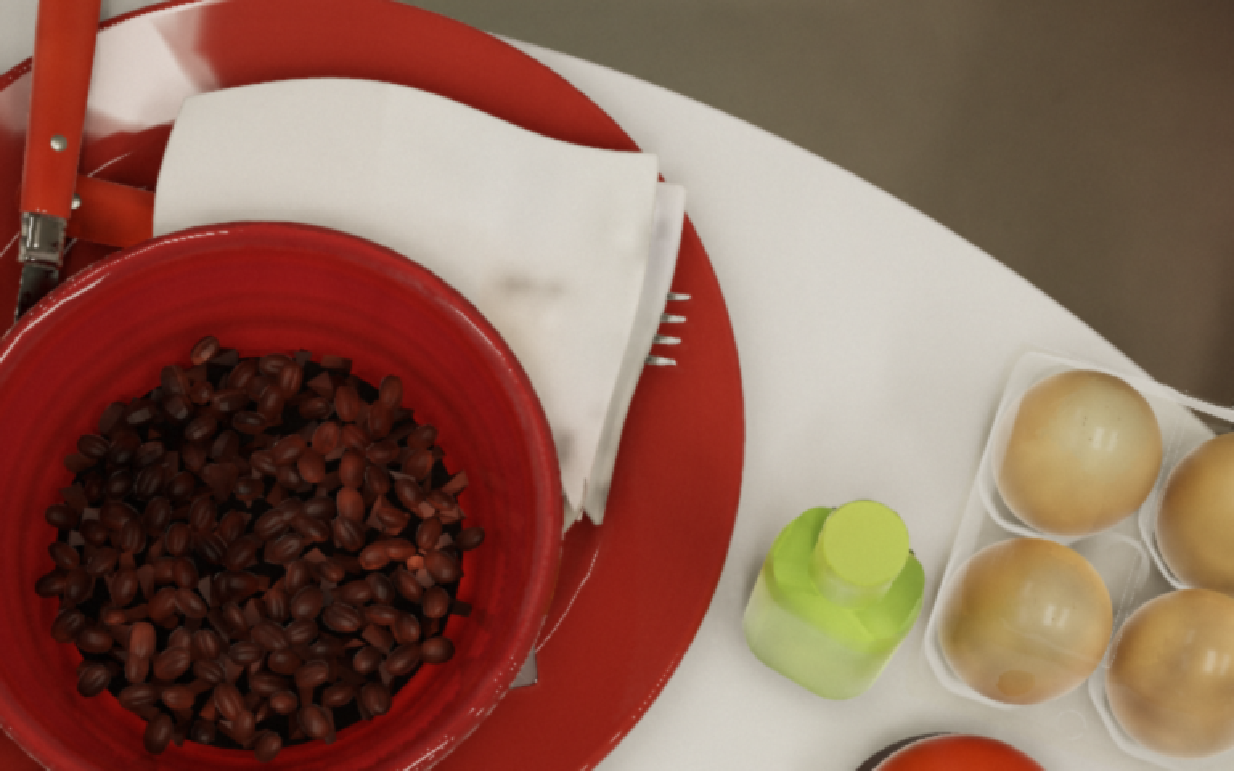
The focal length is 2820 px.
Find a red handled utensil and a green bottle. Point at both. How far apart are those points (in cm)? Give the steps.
Red handled utensil: pixel (61, 126), depth ≈ 78.0 cm
Green bottle: pixel (839, 567), depth ≈ 67.1 cm
Offset across the image ≈ 23.6 cm
Depth offset = 78.0 − 67.1 = 10.9 cm
Straight-line distance = √(offset across the image² + depth offset²) = √(23.6² + 10.9²) = 26.0 cm
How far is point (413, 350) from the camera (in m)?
0.767
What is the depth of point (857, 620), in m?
0.699
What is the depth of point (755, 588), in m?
0.741
